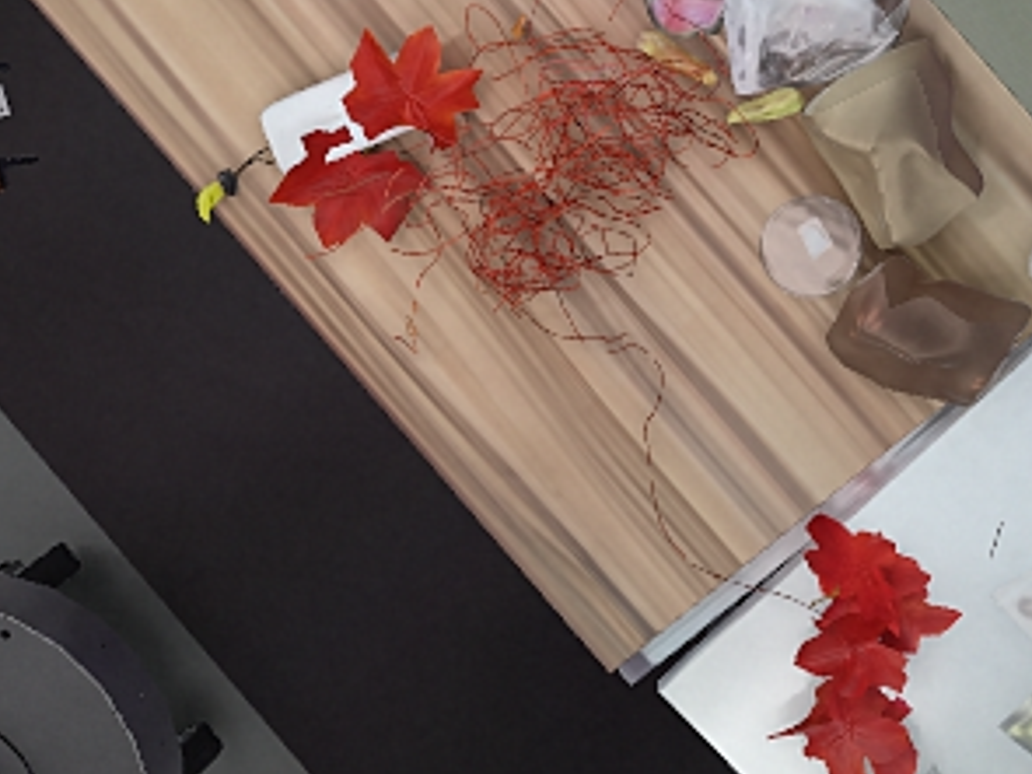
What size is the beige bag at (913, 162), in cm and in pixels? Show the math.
True size: about 14.9 cm
Edges: (857, 68), (948, 220)
Size in pixels = sqrt((948 - 857)^2 + (220 - 68)^2) = 177 px
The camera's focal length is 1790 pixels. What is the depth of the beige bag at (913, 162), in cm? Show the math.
Depth = focal length * true size / size in pixels = 1790 * 14.9 / 177 = 150.7 cm
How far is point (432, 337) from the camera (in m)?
1.616
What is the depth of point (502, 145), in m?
1.589
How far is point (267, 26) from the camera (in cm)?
160.4
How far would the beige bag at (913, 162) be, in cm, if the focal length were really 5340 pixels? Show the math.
Depth = focal length * true size / size in pixels = 5340 * 14.9 / 177 = 449.5 cm
